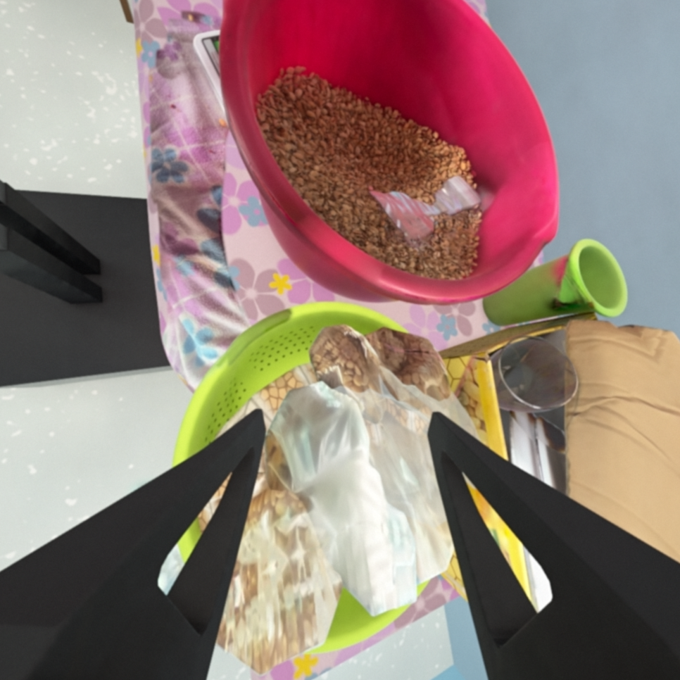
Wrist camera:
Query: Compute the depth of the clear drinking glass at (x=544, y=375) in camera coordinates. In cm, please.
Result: 32.9 cm
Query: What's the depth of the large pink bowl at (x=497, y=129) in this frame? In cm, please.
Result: 39.2 cm
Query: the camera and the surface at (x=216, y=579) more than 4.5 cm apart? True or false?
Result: True
